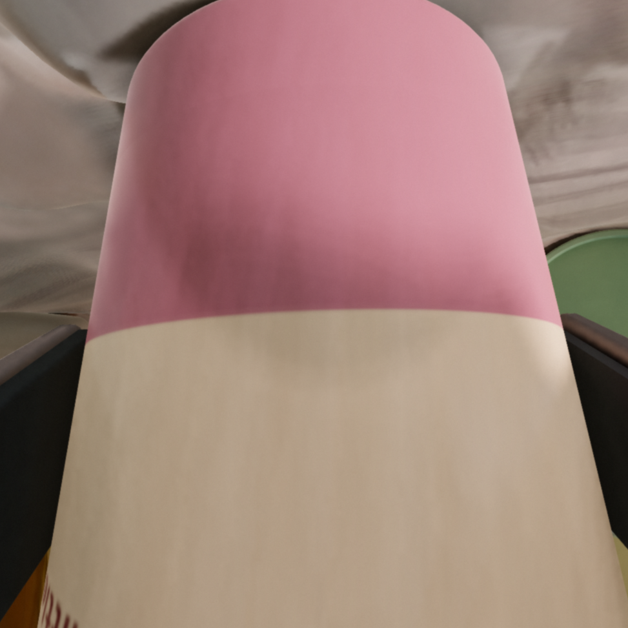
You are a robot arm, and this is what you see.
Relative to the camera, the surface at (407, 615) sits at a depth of 0.033 m.
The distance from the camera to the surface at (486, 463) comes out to 0.038 m.
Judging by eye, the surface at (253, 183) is 0.044 m from the camera.
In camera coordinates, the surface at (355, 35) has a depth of 0.048 m.
